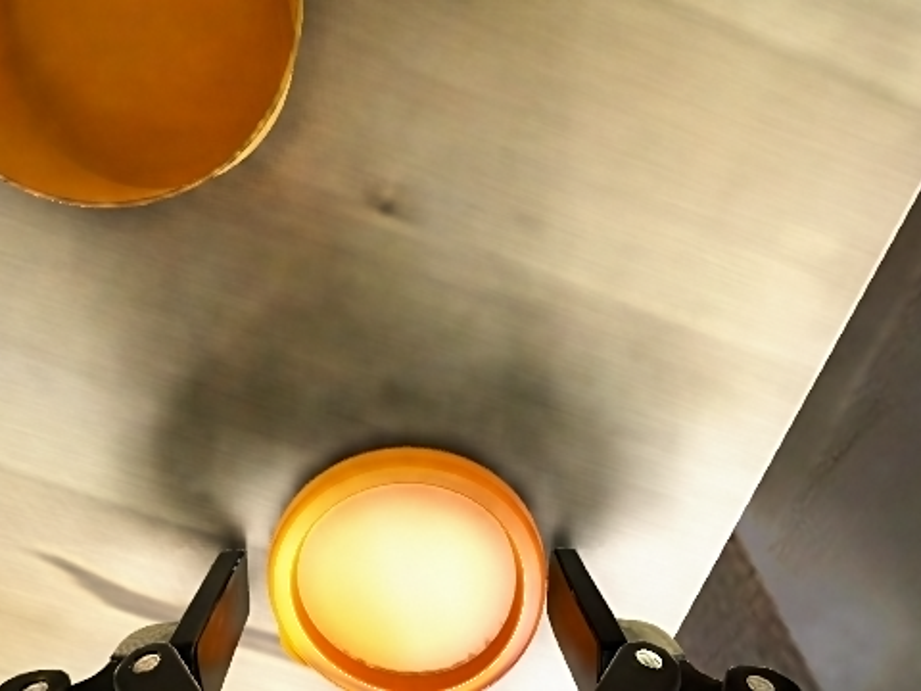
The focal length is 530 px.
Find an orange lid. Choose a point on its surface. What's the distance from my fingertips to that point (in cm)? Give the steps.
Where the fingertips would meet: at (397, 550), depth ≈ 16.5 cm
Orange lid: at (401, 605), depth ≈ 15.3 cm
Forward = object depth - fingertip depth = 15.3 - 16.5 = -1.2 cm
Right of the fingertips ≈ 0.1 cm
Down from the fingertips ≈ 1.1 cm
Total distance = sqrt(forward^2 + right^2 + down^2) = sqrt((-1.2)^2 + 0.1^2 + 1.1^2) = 1.6 cm
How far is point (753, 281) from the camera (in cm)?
13.6
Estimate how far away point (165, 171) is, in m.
0.129
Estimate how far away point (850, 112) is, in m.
0.127
